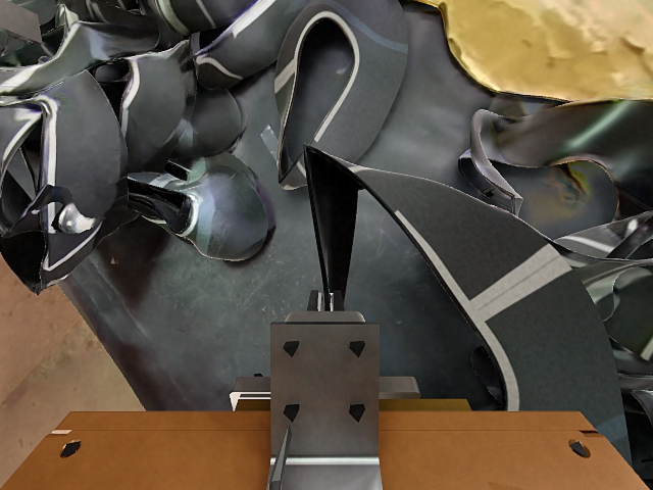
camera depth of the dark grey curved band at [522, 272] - 14.9 centimetres
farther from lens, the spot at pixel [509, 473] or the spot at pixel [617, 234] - the spot at pixel [617, 234]
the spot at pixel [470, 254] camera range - 14.9 centimetres
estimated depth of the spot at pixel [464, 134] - 31.9 centimetres
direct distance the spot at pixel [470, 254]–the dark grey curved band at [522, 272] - 3.0 centimetres
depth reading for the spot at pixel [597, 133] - 27.6 centimetres
